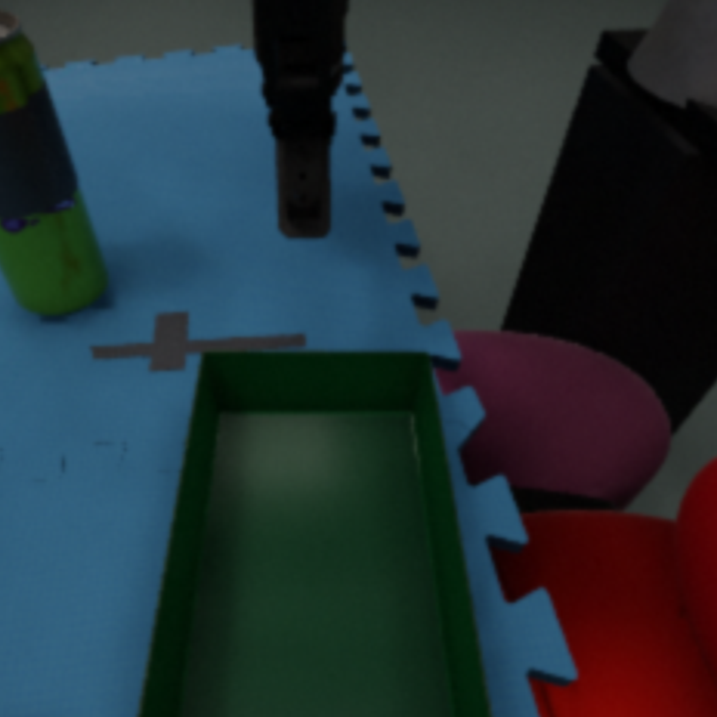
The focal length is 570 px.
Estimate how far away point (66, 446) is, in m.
0.283
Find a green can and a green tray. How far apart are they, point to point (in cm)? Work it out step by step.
Green can: pixel (44, 248), depth ~ 30.6 cm
Green tray: pixel (316, 452), depth ~ 27.9 cm
Gap in the image plane ~ 18.2 cm
Depth gap = 30.6 - 27.9 = 2.7 cm
Straight-line distance = sqrt(gap in the image plane**2 + depth gap**2) = sqrt(18.2**2 + 2.7**2) = 18.4 cm
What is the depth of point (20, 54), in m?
0.252
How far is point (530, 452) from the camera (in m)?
0.371
